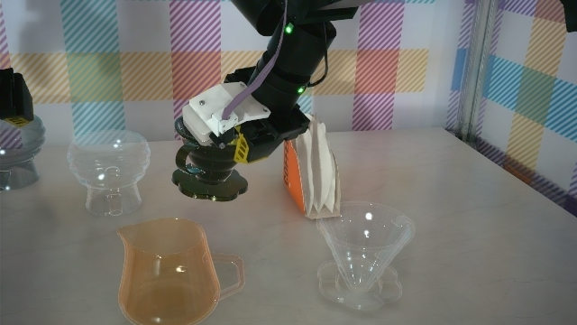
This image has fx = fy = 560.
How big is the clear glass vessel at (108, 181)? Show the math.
Physical span ≈ 12.2 cm
Edge pixels: (108, 130), (108, 215)
Span in pixels = 215 − 130 = 85 px
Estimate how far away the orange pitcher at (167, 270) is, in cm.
54.6
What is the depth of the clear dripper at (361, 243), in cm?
66.1
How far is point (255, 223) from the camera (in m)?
0.767
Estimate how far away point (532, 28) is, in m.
0.994
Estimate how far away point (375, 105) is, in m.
1.123
